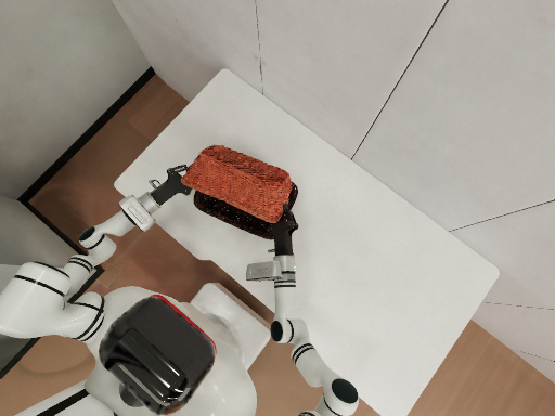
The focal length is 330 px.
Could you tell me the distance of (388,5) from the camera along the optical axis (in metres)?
0.594

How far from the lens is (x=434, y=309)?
106.3cm

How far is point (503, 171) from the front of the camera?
2.390 feet

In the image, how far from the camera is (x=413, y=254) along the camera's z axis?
3.612 ft

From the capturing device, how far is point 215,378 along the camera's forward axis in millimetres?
586

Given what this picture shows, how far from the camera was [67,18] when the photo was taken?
1.442 meters

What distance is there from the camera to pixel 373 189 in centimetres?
114.9

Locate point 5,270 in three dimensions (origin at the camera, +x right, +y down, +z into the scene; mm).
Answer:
(-980, 225, 1204)

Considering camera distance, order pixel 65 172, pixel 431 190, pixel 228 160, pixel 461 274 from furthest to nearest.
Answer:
pixel 65 172
pixel 461 274
pixel 431 190
pixel 228 160

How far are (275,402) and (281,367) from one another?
164 mm

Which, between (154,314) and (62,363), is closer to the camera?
(154,314)

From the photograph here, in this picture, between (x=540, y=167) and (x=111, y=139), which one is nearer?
(x=540, y=167)

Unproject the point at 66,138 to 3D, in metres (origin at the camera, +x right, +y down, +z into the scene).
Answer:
(-1.172, -0.389, 1.855)

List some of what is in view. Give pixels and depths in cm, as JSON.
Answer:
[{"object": "orange basket", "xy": [202, 169], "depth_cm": 87.5}]

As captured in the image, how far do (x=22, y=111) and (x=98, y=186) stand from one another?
523mm

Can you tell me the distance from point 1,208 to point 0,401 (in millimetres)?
983

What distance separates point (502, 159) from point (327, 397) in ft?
1.997

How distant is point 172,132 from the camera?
1.197m
